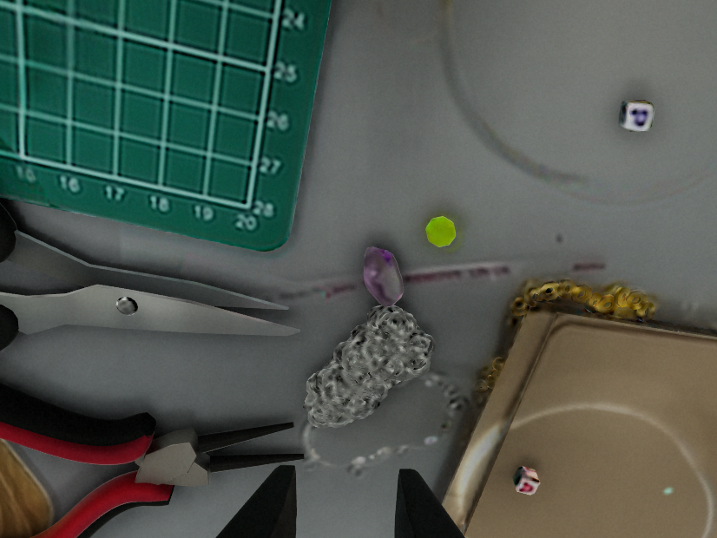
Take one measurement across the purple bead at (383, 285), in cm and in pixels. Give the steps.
True size ~ 1.5 cm
Opposite edges: (376, 248), (388, 307)
Size in pixels = sqrt((388 - 376)**2 + (307 - 248)**2) = 60 px
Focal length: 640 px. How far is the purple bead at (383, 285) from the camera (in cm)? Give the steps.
Distance from the camera = focal length * true size / size in pixels = 640 * 1.5 / 60 = 16.0 cm
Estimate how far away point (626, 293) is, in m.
0.161
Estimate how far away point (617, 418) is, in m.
0.173
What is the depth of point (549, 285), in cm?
15.9
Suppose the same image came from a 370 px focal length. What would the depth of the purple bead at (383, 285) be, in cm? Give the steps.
Distance from the camera = focal length * true size / size in pixels = 370 * 1.5 / 60 = 9.2 cm
